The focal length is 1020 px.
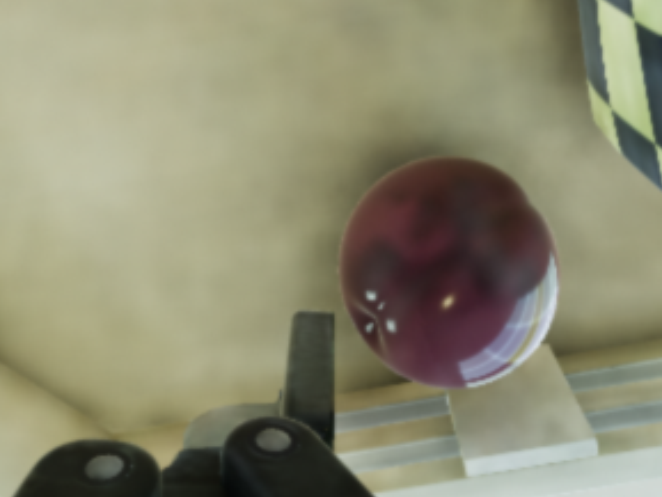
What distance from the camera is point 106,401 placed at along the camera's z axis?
0.951ft

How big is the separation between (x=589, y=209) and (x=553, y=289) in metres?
0.045

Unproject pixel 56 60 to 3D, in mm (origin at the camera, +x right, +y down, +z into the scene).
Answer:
(-70, -48, 256)

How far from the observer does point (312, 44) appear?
256 millimetres

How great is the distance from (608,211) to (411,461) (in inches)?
3.28

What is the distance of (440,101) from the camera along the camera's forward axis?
262 millimetres

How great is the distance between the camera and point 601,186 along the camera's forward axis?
270 mm

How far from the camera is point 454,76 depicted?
260 millimetres

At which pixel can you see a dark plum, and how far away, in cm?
[475, 234], 22.7 cm

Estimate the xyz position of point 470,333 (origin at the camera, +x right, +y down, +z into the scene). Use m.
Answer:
(0.031, 0.018, 0.227)

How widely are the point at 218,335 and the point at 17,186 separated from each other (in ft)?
0.222

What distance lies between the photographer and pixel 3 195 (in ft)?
0.881

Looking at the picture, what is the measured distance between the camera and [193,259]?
276mm

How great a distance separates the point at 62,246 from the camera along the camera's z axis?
0.274m

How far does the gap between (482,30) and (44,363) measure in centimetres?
15.0
